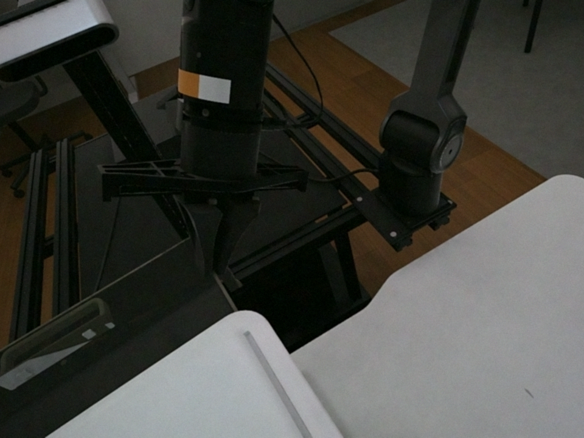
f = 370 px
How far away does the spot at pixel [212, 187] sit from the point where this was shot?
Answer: 25.9 cm.
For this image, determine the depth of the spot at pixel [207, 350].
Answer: 24.9 cm.
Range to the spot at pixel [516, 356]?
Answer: 45.7 cm.
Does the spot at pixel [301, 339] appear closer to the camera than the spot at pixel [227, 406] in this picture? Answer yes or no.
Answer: No.
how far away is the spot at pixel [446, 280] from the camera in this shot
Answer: 54.8 cm.
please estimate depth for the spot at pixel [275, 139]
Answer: 85.1 cm.
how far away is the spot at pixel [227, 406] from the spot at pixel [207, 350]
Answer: 4.1 cm.
